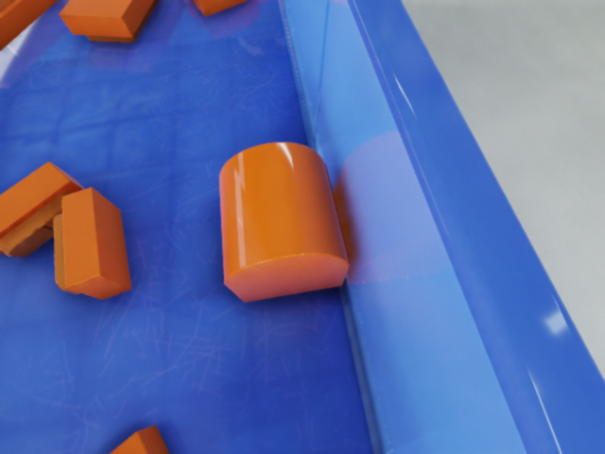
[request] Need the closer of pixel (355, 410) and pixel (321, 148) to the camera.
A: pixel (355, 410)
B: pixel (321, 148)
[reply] A
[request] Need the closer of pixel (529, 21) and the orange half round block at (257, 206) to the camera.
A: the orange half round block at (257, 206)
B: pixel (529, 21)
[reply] A
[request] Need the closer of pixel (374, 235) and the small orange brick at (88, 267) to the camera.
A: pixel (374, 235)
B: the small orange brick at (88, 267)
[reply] A
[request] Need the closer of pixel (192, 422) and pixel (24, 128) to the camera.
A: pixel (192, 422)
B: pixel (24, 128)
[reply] A
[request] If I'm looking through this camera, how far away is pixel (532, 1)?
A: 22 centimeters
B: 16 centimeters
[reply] B
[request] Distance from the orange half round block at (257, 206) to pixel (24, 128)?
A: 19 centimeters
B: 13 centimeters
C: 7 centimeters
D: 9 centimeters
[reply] B
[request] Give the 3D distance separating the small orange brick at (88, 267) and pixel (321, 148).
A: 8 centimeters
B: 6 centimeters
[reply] A
